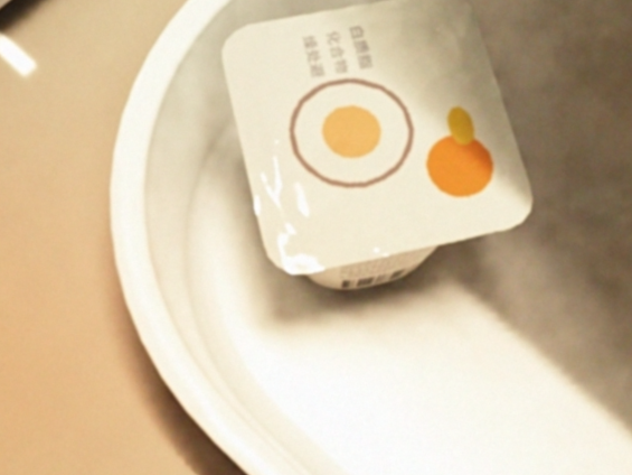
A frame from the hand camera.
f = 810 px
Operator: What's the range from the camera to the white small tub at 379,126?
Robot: approx. 192 millimeters
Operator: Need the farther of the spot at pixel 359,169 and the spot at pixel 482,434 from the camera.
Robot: the spot at pixel 482,434
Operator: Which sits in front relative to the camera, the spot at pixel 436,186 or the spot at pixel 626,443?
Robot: the spot at pixel 436,186
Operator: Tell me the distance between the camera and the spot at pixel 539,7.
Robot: approx. 278 millimeters
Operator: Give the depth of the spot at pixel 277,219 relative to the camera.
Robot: approx. 184 millimeters
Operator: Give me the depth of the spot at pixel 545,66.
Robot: approx. 270 millimeters
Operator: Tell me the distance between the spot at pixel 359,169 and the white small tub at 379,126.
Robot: approx. 12 millimeters
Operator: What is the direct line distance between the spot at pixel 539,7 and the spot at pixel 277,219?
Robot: approx. 146 millimeters
